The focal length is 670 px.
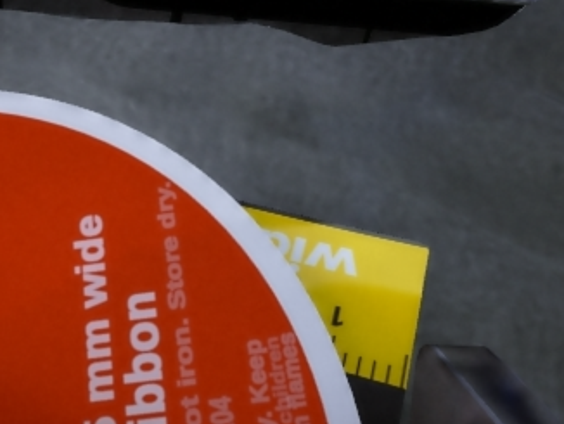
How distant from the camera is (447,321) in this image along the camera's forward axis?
158mm

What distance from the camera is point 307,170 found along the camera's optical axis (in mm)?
173

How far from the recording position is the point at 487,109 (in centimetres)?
18.0

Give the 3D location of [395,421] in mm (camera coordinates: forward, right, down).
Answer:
(90, 14, 28)

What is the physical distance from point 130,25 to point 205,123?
40mm

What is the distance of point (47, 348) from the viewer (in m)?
0.068

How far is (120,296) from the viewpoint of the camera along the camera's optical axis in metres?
0.070

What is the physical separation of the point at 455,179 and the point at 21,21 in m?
0.127

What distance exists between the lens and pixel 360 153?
0.176m

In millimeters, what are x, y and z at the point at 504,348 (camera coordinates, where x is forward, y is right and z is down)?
(156, 48, 30)

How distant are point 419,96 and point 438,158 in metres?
0.018

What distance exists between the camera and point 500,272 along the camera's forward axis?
164 millimetres

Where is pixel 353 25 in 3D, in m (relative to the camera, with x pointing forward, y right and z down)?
(0.209, 0.020, -0.055)

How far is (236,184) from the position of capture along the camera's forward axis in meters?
0.170

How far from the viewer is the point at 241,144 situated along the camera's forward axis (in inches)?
6.93
